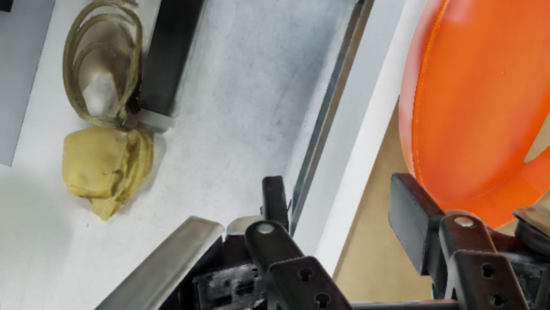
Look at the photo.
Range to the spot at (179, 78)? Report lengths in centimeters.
around 71.4 cm
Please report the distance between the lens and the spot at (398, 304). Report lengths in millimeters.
around 98 mm
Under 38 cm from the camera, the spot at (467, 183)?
yes
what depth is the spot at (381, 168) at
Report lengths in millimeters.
around 297 mm
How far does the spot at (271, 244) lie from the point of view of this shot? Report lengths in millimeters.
around 116 mm
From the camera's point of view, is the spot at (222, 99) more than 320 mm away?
yes
